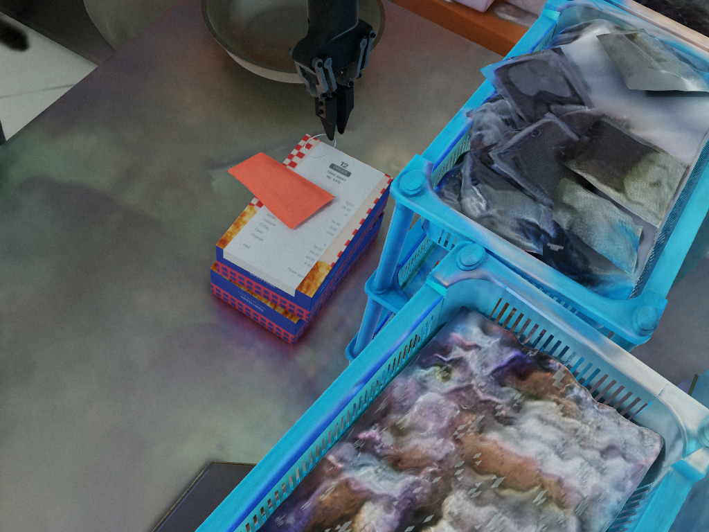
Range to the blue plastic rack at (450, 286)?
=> ~17.9 in
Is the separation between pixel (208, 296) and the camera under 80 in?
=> yes
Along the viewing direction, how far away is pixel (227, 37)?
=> ~38.8 in
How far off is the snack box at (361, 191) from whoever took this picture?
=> ~30.0 in
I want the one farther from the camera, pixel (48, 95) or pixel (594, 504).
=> pixel (48, 95)
